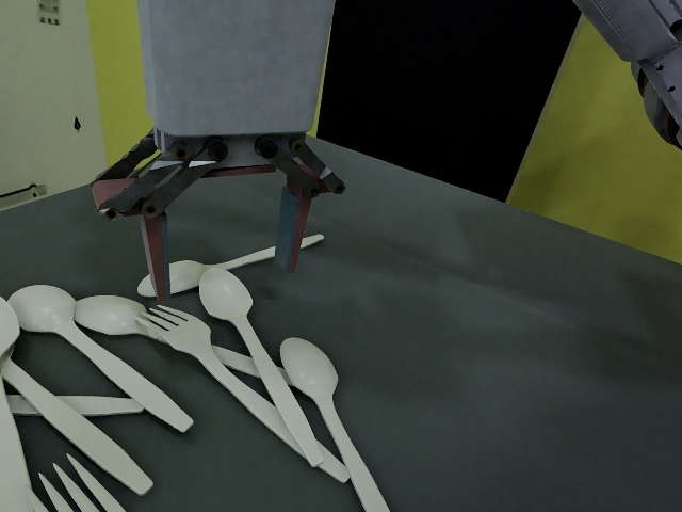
Find the distance between the white plastic spoon at [227, 292] and the camera. Measure in inches. Just the number.
Answer:
13.1
Find the distance between the spot at [310, 380] and the camera. Measure in inches. Just the number.
Answer:
10.5
Find the distance between the spot at [339, 197] and the camera. Measure in inches. Just the number.
Answer:
20.2
Find the distance between the spot at [61, 447] and the camera. Measure in inches. Just the number.
Answer:
8.7
Find the distance between the spot at [57, 506] and the camera. Measure in inches. Just the number.
Answer:
7.5
Find the distance between the spot at [136, 67] and the camera. Measure in inches. Just the number.
Answer:
47.5
What's the z-distance of the spot at [37, 239] from the camera (inches)? Just the number.
Answer:
14.0
What's the range from the camera to the spot at [405, 307] (inches)? Just the number.
Answer:
14.2
